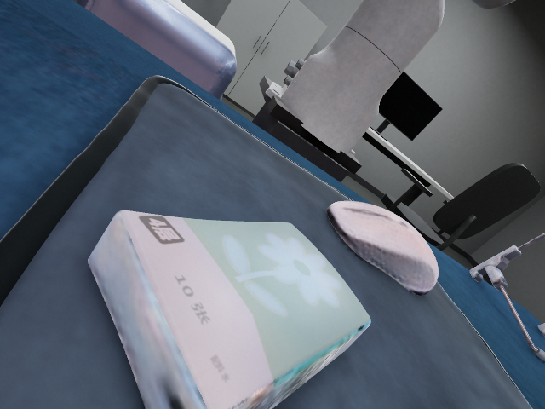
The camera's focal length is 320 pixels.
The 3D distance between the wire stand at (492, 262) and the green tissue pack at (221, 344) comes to 50.8 centimeters.
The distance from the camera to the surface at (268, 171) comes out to 23.4 centimeters.
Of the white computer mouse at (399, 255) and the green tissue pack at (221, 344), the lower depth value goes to the green tissue pack.
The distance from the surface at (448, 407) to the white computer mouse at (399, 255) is 9.5 centimeters.
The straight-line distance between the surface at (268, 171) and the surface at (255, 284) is 15.1 centimeters.
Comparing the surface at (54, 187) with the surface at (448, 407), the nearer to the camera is the surface at (54, 187).
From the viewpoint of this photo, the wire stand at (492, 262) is 45.8 centimeters away.
